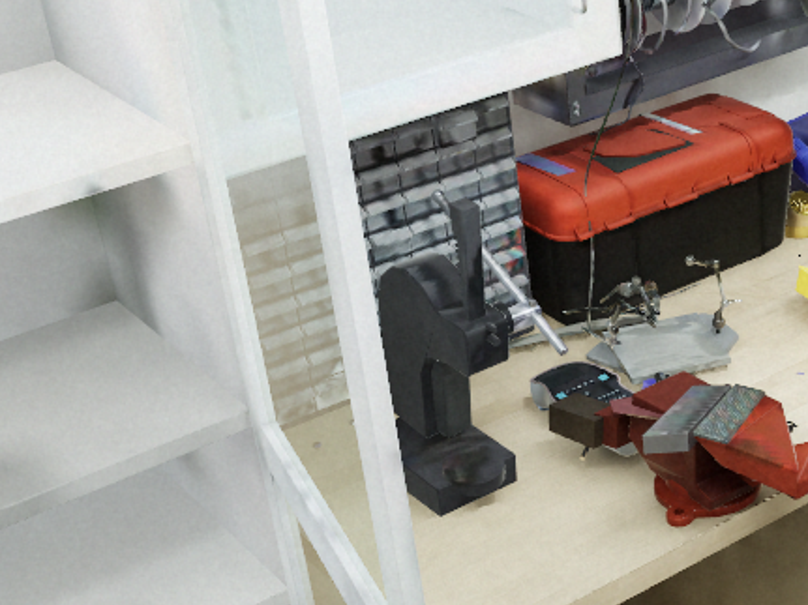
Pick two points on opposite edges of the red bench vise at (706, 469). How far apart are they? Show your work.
Physical size ≈ 17.8 cm
Edge pixels: (694, 518), (728, 383)
Apparent size = √((728 − 694)² + (518 − 383)²) = 139 px
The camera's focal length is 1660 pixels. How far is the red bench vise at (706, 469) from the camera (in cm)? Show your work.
Depth = focal length × physical size / apparent size = 1660 × 17.8 / 139 = 212.6 cm
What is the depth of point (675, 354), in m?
2.389
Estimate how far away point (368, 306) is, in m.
1.281
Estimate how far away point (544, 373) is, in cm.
230.7
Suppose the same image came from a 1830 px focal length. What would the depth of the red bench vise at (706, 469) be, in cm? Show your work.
Depth = focal length × physical size / apparent size = 1830 × 17.8 / 139 = 234.3 cm
